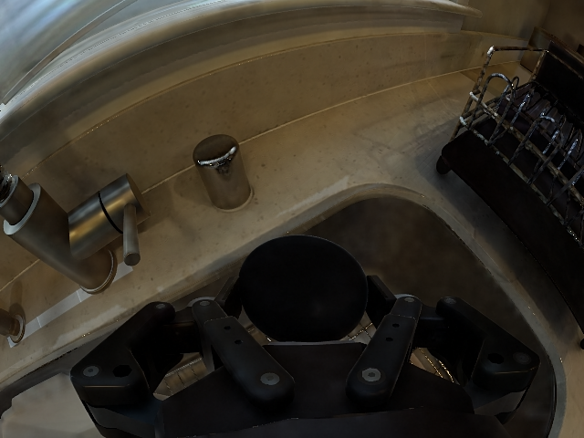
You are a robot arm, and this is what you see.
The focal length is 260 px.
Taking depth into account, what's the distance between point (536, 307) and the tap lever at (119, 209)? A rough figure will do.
They're about 42 cm apart.
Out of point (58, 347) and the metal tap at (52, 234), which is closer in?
Looks like the metal tap at (52, 234).
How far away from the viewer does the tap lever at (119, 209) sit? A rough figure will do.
About 18 cm.
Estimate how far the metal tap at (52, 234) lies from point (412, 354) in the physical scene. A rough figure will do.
~51 cm
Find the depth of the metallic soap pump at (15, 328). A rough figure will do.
Around 16 cm.
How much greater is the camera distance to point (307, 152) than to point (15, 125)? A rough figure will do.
Point (307, 152) is farther by 19 cm.
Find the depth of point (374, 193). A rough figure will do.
I'd estimate 28 cm.
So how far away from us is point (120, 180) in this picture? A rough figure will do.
Estimated at 18 cm.
